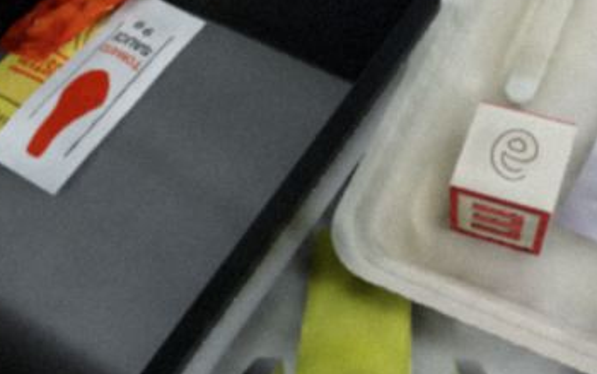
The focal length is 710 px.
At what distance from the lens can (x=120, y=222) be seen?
0.243m

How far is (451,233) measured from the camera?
0.220 meters

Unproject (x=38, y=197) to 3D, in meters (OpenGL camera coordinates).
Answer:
(-0.087, -0.004, -0.253)

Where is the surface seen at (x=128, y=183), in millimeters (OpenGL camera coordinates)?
(-56, 1, -250)

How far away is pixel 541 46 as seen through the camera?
244 millimetres

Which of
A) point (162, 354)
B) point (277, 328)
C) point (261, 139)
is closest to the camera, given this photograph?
point (162, 354)

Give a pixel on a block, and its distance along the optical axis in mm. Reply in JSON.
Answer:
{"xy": [515, 212], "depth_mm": 193}

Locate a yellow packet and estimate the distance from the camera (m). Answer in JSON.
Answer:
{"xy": [9, 79], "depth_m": 0.275}

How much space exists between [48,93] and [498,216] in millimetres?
165

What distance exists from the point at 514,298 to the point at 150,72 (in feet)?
0.499

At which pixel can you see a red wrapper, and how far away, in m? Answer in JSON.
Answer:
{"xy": [40, 38], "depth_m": 0.279}

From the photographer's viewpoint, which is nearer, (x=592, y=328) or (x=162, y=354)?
(x=162, y=354)

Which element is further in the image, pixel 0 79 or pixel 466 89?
pixel 0 79

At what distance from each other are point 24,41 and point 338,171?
0.137 m

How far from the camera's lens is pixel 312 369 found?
185 mm

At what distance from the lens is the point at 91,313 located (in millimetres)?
229

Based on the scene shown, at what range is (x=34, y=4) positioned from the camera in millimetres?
296

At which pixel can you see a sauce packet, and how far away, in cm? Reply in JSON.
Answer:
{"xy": [118, 84], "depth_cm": 26.6}

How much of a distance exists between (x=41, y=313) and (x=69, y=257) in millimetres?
20

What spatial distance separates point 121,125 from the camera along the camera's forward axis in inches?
10.31

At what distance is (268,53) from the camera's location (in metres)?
0.266
